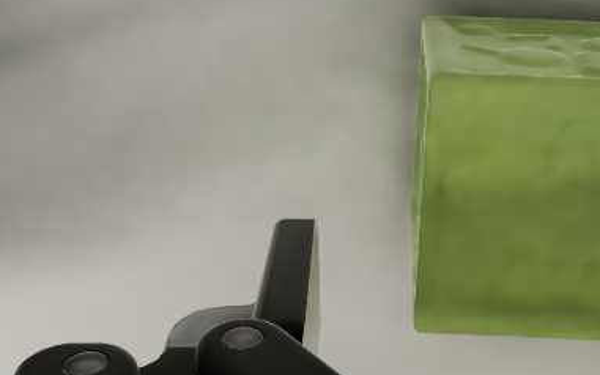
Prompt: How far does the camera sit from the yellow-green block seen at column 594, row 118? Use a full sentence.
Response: The range from the camera to the yellow-green block seen at column 594, row 118 is 16.5 centimeters.

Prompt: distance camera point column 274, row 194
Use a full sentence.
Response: Point column 274, row 194 lies at roughly 23.4 centimeters from the camera.

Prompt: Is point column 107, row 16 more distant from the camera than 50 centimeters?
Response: Nope

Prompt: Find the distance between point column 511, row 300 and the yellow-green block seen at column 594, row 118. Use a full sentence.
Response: Point column 511, row 300 and the yellow-green block seen at column 594, row 118 are 3.9 centimeters apart.

